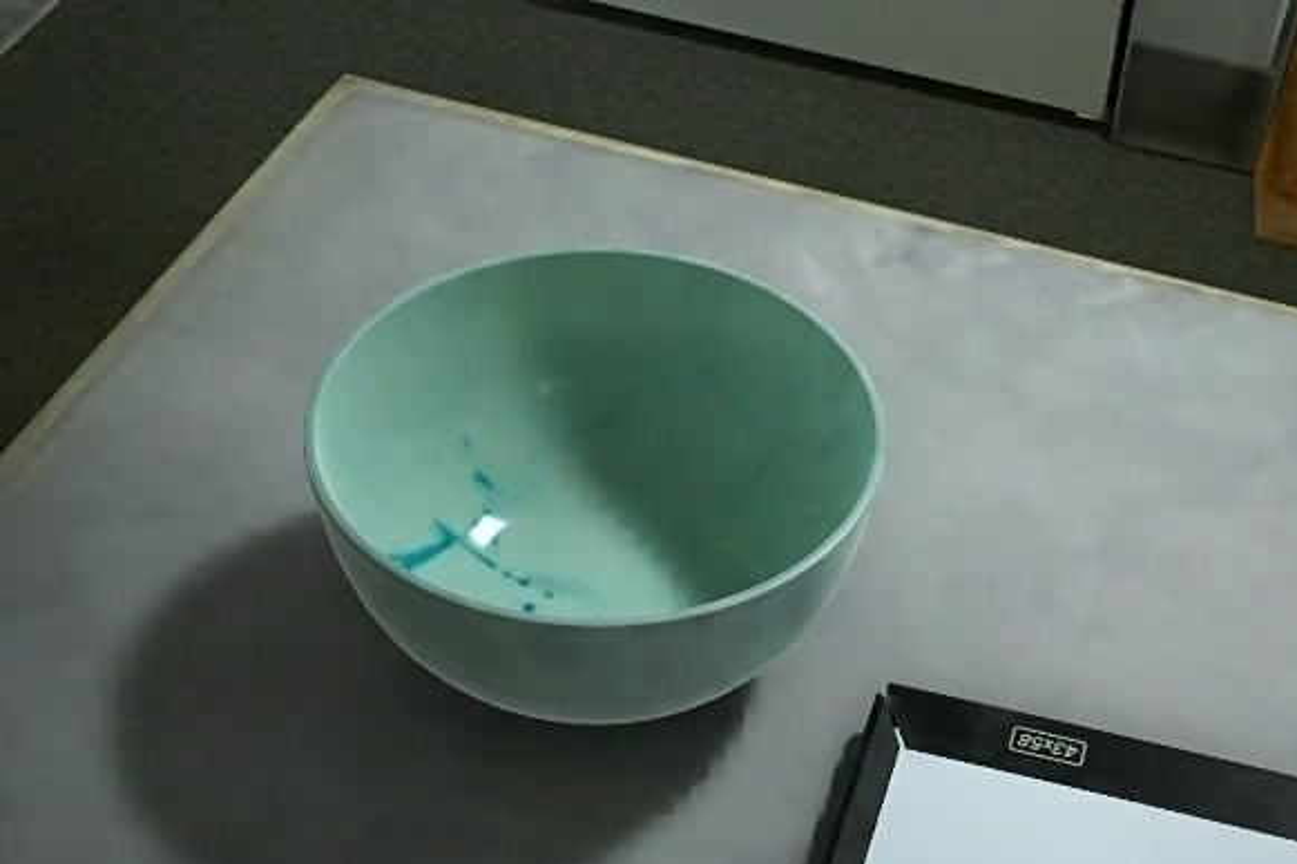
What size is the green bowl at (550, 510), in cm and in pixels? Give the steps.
Real size ≈ 14.8 cm
Edges: (310, 484), (878, 484)
Apparent size = 878 - 310 = 568 px
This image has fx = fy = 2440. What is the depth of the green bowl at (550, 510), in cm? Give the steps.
Distance = focal length · real size / apparent size = 2440 · 14.8 / 568 = 63.6 cm
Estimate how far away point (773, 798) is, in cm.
64.3
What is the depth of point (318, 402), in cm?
63.1
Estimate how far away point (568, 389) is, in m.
0.71
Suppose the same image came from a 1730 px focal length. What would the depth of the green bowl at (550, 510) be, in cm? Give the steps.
Distance = focal length · real size / apparent size = 1730 · 14.8 / 568 = 45.1 cm
